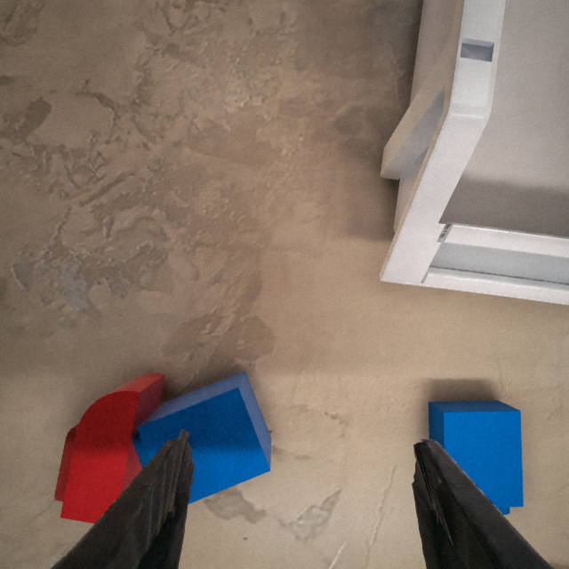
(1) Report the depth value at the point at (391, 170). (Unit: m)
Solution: 0.164
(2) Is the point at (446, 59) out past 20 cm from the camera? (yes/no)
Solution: No
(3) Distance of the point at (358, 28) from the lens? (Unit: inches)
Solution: 7.0
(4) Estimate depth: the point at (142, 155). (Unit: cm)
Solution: 17.4
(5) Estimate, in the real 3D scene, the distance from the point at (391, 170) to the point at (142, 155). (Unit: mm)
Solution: 109
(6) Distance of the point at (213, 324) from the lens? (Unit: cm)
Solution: 17.2
